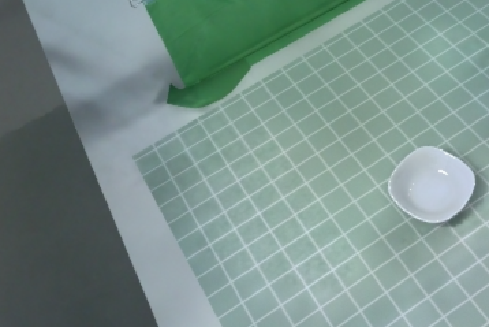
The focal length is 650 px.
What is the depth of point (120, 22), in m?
1.439
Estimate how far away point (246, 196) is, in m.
1.122
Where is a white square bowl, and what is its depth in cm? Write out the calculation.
Pixel: (425, 193)
Endpoints: (399, 163), (464, 206)
Size in the image = sqrt((464 - 399)^2 + (206 - 163)^2) = 78 px
Actual size: about 12.7 cm
Depth = focal length * actual size / size in the image = 650 * 12.7 / 78 = 105.8 cm
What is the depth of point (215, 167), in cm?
116.8
